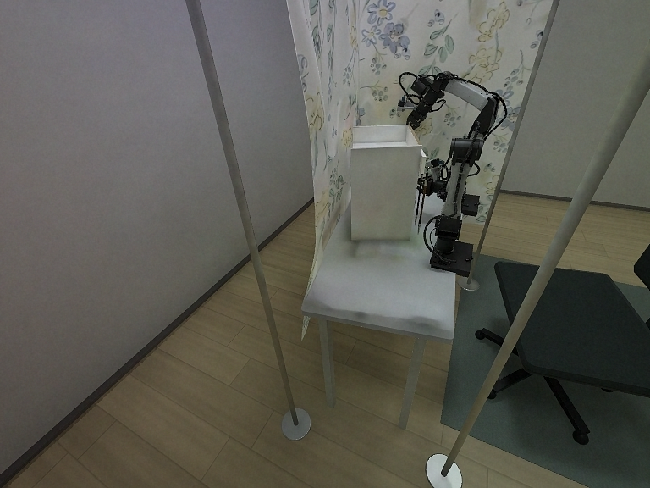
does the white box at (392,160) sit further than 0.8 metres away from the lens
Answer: yes
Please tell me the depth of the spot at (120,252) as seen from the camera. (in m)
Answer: 1.43
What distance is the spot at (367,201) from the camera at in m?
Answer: 1.12
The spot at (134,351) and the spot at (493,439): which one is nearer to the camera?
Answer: spot at (493,439)
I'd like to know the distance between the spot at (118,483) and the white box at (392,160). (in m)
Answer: 1.69
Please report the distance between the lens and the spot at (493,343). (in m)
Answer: 1.61
